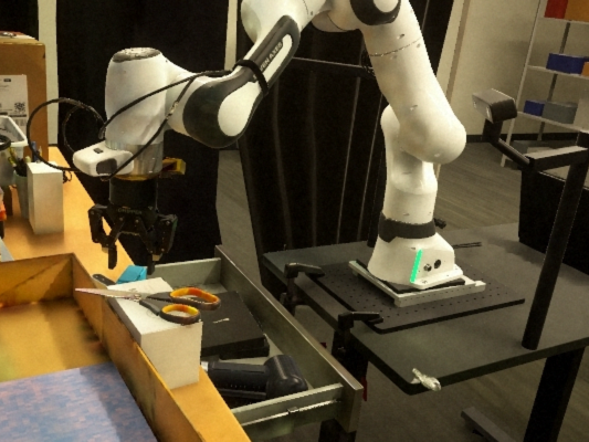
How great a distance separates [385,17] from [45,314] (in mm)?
749

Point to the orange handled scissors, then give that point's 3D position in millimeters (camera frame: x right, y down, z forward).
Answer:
(147,300), at (-190, 102, 798)

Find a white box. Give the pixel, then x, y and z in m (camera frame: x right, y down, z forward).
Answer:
[42, 182], at (-0.475, -0.072, 1.156)

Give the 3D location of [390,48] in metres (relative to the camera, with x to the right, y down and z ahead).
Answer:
(0.185, -0.333, 1.201)

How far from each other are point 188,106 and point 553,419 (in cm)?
165.4

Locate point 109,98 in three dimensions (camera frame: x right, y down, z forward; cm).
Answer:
(-26.8, -17.7, 89.3)

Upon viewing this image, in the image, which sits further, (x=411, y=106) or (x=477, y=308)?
(x=477, y=308)

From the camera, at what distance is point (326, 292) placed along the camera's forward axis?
1422 millimetres

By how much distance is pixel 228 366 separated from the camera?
1.02 metres

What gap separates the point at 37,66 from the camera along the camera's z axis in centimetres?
148.0

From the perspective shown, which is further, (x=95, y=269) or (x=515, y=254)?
(x=515, y=254)

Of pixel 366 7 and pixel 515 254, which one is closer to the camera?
pixel 366 7

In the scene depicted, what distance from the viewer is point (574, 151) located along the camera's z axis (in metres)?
1.10

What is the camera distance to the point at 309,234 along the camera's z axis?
2846 millimetres

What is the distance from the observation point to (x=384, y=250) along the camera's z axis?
139.1cm

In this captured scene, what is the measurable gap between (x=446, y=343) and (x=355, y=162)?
1655mm

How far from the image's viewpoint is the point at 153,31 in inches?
79.49

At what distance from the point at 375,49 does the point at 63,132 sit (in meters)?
0.61

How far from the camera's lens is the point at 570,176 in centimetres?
116.1
